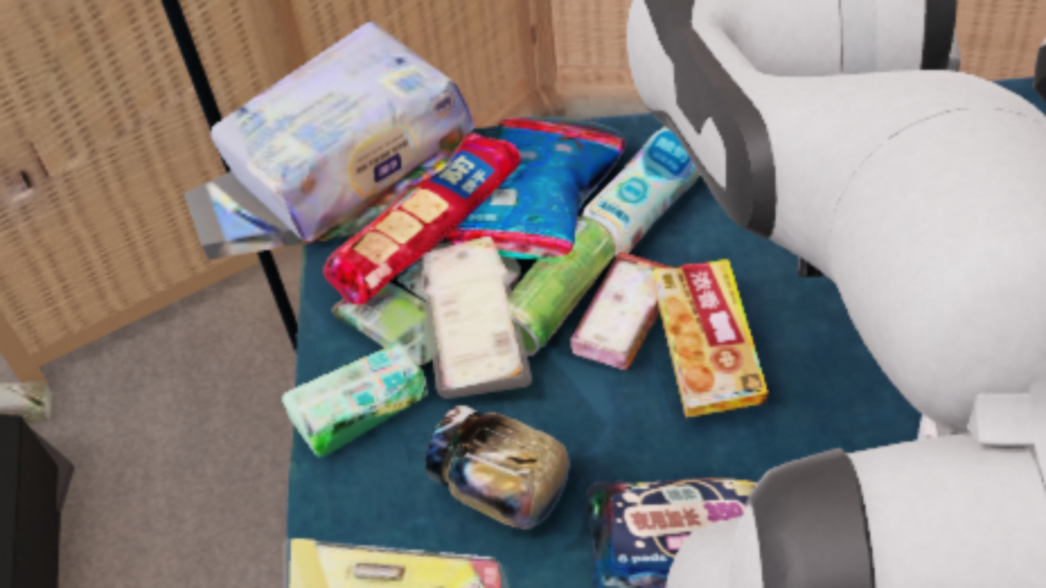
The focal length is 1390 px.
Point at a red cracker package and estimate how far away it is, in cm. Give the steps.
Position in the image: (355, 264)
Opposite edges: (337, 290), (508, 141)
Size in the image = √((508 - 337)² + (290 - 141)²) = 227 px
True size ≈ 23.9 cm
Distance from the camera = focal length × true size / size in the image = 1390 × 23.9 / 227 = 146.3 cm
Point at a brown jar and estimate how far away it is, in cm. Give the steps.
Position in the image: (476, 471)
Opposite edges: (450, 441), (558, 495)
Size in the image = √((558 - 450)² + (495 - 441)²) = 121 px
True size ≈ 10.9 cm
Distance from the camera = focal length × true size / size in the image = 1390 × 10.9 / 121 = 125.2 cm
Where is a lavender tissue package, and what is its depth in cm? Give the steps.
Position in the image: (379, 118)
Opposite edges: (251, 191), (432, 67)
Size in the image = √((432 - 251)² + (191 - 67)²) = 219 px
True size ≈ 22.9 cm
Distance from the camera = focal length × true size / size in the image = 1390 × 22.9 / 219 = 145.3 cm
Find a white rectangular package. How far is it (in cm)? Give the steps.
Position in the image: (492, 341)
Opposite edges: (428, 324), (511, 310)
Size in the image = √((511 - 428)² + (324 - 310)²) = 84 px
True size ≈ 8.5 cm
Distance from the camera = focal length × true size / size in the image = 1390 × 8.5 / 84 = 140.7 cm
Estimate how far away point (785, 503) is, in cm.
50.3
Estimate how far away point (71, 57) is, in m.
1.890
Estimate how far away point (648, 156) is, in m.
1.437
